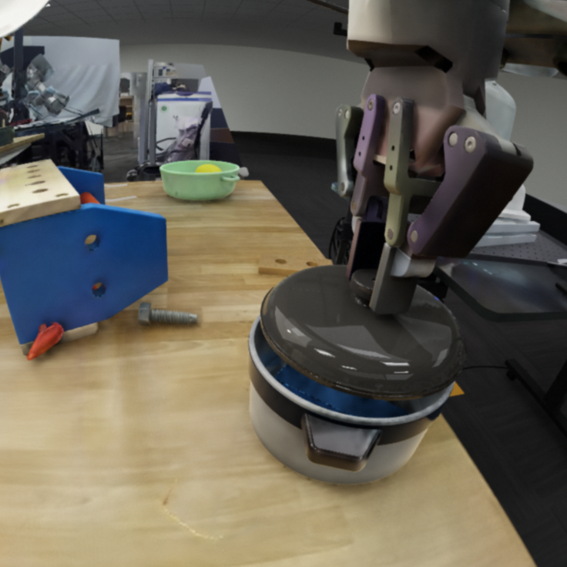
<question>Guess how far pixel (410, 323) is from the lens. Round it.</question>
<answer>19 centimetres</answer>
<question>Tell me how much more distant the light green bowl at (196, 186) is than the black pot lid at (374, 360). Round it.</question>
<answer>48 centimetres</answer>
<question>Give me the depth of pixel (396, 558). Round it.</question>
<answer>15 centimetres</answer>
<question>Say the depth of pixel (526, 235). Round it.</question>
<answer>68 centimetres</answer>
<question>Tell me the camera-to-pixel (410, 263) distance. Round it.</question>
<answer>16 centimetres</answer>
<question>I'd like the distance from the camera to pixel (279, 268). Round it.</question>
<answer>42 centimetres</answer>
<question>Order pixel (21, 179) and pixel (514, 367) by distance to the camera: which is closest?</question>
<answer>pixel (21, 179)</answer>
